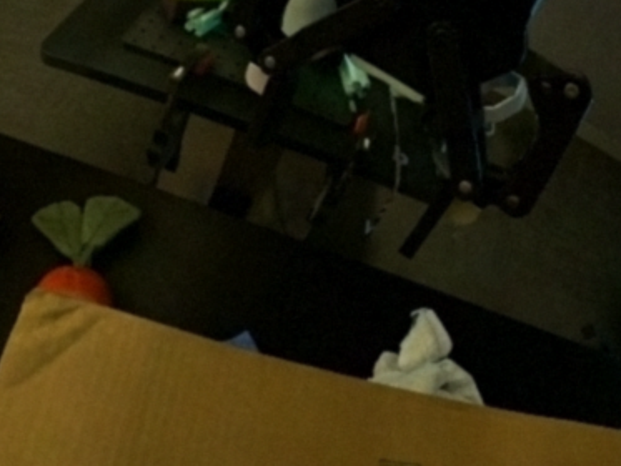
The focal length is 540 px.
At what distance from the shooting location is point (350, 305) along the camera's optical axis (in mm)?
672

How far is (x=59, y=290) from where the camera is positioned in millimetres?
472

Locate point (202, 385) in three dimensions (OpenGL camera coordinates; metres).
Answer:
(-0.058, -0.084, -0.282)

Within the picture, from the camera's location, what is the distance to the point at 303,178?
4.755 ft

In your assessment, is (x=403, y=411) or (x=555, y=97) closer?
(x=555, y=97)

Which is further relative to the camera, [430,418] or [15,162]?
[15,162]

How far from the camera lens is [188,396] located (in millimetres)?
275

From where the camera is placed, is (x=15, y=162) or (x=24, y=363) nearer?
(x=24, y=363)

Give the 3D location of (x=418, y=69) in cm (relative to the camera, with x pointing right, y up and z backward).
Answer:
(4.2, 6.1, -19.4)

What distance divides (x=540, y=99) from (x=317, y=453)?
21.4cm

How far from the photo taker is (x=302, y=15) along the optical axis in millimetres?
643

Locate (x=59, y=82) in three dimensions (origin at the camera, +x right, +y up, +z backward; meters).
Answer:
(-0.861, 0.531, -1.667)

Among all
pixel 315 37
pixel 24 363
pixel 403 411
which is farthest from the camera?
pixel 403 411

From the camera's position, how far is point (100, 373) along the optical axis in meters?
0.261

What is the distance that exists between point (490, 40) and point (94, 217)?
0.503 meters

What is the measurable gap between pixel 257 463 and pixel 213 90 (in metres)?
0.469

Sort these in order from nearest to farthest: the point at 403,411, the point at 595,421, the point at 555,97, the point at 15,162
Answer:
the point at 555,97, the point at 403,411, the point at 15,162, the point at 595,421

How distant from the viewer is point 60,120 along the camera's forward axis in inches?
62.04

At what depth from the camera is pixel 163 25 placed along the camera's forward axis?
25.42 inches

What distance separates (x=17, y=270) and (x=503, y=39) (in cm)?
53.9

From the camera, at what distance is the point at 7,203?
22.35 inches

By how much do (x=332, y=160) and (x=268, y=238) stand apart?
130 millimetres

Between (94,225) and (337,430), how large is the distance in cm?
39.3
